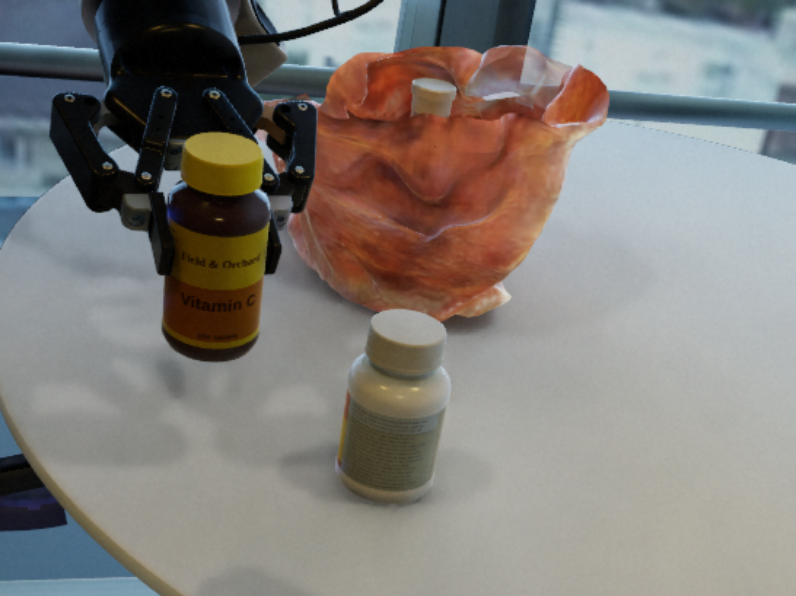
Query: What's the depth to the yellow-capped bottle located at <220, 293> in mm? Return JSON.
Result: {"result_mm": 642}
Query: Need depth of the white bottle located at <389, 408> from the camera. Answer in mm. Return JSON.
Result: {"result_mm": 669}
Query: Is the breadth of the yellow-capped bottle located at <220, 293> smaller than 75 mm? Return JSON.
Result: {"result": true}
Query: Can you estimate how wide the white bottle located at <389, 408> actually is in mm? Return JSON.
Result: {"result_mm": 52}
